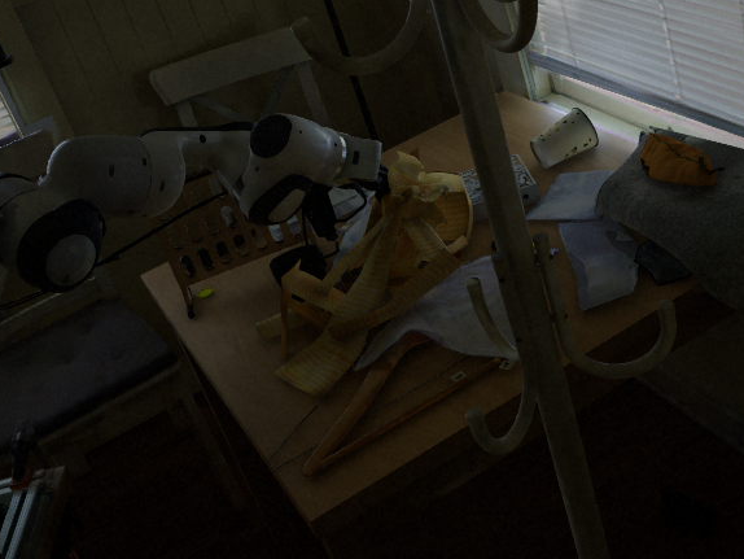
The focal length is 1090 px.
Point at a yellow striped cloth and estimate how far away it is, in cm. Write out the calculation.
Pixel: (432, 201)
Edges: (277, 376), (460, 175)
Apparent size = sqrt((460 - 277)^2 + (376 - 175)^2) = 272 px
True size ≈ 46.2 cm
Depth = focal length * true size / apparent size = 1090 * 46.2 / 272 = 185.1 cm
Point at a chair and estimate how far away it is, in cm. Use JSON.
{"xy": [183, 88], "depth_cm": 279.3}
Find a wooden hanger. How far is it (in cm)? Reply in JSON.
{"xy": [320, 455], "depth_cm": 152.6}
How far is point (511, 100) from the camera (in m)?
2.41
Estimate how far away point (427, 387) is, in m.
1.61
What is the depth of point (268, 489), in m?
2.41
